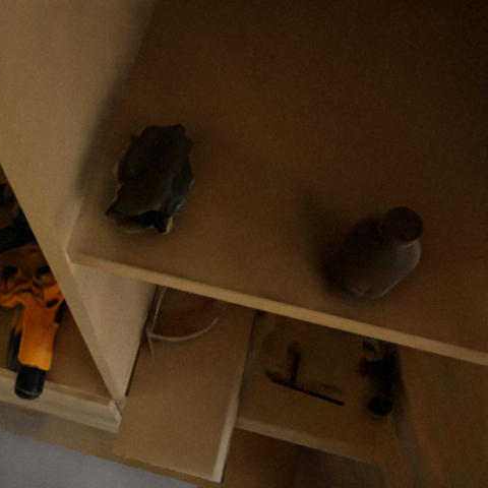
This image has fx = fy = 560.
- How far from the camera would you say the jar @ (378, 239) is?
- 0.255 meters
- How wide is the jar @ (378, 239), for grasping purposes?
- 0.033 meters
